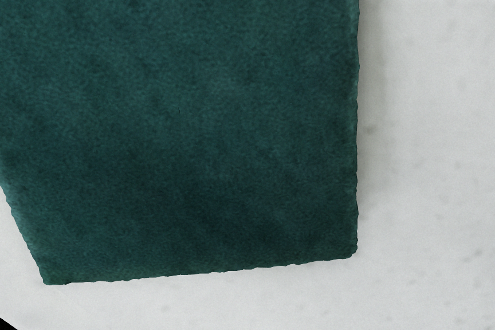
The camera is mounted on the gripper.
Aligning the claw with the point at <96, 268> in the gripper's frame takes 38 mm left and 29 mm down.
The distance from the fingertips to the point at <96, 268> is 55 mm.
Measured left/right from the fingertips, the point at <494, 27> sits 44 mm right.
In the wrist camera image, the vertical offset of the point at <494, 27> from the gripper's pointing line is 20 mm up.
